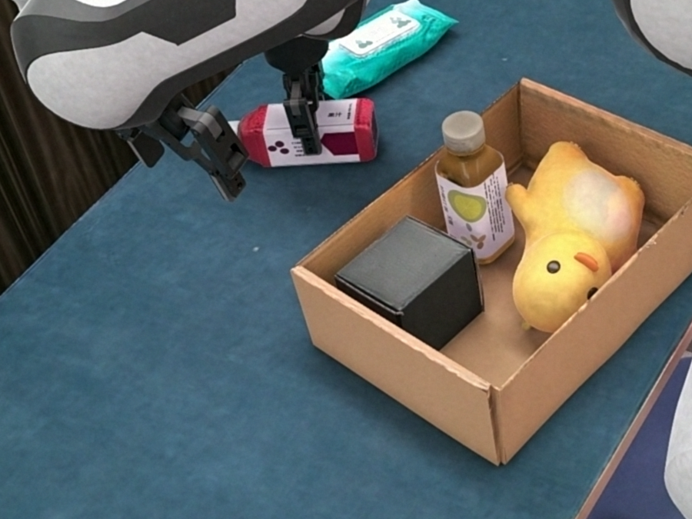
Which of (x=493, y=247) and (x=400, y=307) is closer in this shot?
(x=400, y=307)

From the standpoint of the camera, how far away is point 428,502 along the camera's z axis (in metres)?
1.161

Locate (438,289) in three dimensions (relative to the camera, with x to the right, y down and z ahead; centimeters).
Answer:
(9.0, 2.9, 123.1)

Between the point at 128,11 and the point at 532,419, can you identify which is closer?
the point at 128,11

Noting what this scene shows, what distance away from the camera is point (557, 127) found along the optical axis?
4.550 feet

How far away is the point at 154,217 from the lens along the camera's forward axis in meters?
1.501

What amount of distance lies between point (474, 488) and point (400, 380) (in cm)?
12.6

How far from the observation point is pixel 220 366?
51.90 inches

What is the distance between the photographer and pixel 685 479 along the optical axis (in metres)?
0.715

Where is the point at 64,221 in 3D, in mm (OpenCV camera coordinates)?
(-441, -60, 1977)

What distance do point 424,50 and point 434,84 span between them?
58mm

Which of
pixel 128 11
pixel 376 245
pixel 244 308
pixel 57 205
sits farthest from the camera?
pixel 57 205

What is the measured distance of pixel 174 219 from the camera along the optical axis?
1493 millimetres

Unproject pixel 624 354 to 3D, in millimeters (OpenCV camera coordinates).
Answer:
(276, 94, 1247)

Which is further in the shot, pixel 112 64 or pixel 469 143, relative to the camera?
pixel 469 143

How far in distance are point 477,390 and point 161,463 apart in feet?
1.106

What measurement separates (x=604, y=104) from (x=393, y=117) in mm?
257

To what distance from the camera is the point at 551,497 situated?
1145mm

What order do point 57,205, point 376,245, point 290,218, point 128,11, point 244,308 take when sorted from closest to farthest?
point 128,11
point 376,245
point 244,308
point 290,218
point 57,205

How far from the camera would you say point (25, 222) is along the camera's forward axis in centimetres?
189.4

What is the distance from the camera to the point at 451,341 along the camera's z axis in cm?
128.9

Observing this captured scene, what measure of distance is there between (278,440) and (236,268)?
0.253 m

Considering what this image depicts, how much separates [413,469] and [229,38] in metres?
0.614
